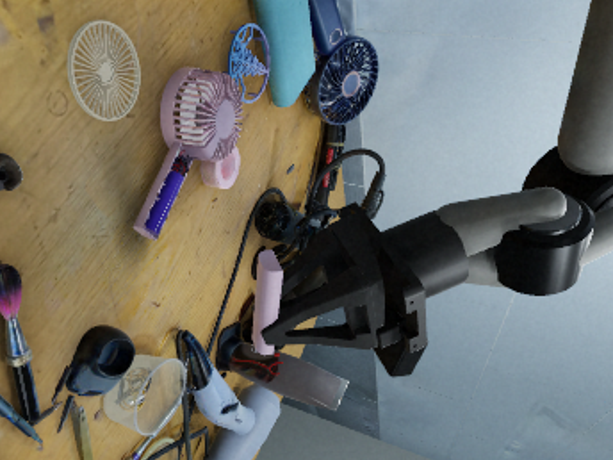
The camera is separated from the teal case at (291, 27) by 503 mm.
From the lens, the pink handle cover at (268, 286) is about 303 mm away.
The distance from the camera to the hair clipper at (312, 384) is 514 mm.
